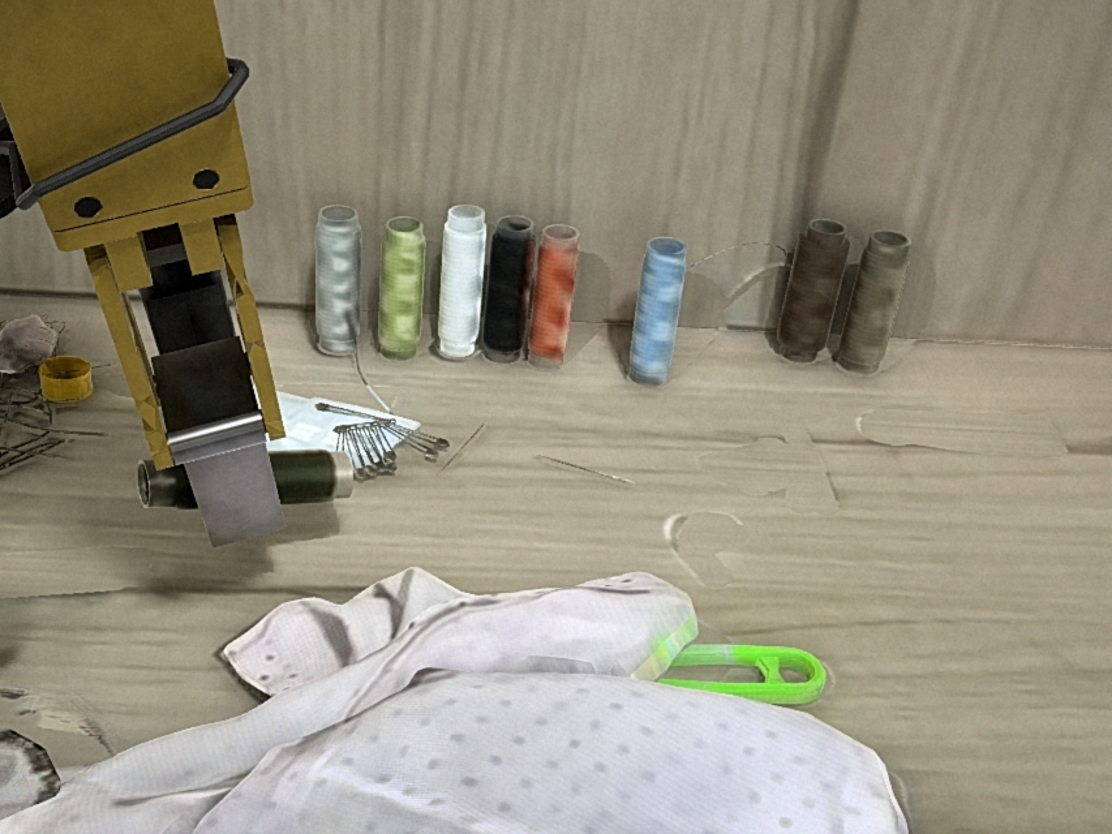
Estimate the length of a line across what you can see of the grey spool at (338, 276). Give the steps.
True span ≈ 5.8 cm
Endpoints: (338, 204), (338, 353)
Apparent span = 353 − 204 = 149 px
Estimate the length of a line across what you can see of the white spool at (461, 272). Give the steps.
True span ≈ 6.0 cm
Endpoints: (457, 357), (466, 204)
Apparent span = √((466 − 457)² + (357 − 204)²) = 153 px
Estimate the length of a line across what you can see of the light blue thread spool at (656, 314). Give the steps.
True span ≈ 5.7 cm
Endpoints: (646, 385), (667, 237)
Apparent span = √((667 − 646)² + (385 − 237)²) = 149 px
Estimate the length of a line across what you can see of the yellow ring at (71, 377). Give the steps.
True span ≈ 1.8 cm
Endpoints: (40, 379), (91, 376)
Apparent span = √((91 − 40)² + (379 − 376)²) = 51 px
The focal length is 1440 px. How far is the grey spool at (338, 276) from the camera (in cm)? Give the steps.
Depth = focal length × true span / apparent span = 1440 × 5.8 / 149 = 56.1 cm
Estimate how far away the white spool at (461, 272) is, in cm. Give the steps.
Depth = focal length × true span / apparent span = 1440 × 6.0 / 153 = 56.5 cm
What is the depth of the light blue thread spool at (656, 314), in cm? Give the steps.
Depth = focal length × true span / apparent span = 1440 × 5.7 / 149 = 55.1 cm
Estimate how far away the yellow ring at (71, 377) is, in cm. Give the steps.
Depth = focal length × true span / apparent span = 1440 × 1.8 / 51 = 50.8 cm
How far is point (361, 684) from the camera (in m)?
0.36
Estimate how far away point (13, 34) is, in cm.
24.2
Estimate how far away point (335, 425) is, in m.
0.52
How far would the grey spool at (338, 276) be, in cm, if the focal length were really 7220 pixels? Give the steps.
Depth = focal length × true span / apparent span = 7220 × 5.8 / 149 = 281.0 cm
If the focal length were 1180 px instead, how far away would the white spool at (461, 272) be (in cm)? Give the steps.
Depth = focal length × true span / apparent span = 1180 × 6.0 / 153 = 46.3 cm
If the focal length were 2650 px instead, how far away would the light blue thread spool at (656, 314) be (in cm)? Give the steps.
Depth = focal length × true span / apparent span = 2650 × 5.7 / 149 = 101.4 cm
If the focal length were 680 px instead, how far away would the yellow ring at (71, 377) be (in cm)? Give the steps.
Depth = focal length × true span / apparent span = 680 × 1.8 / 51 = 24.0 cm
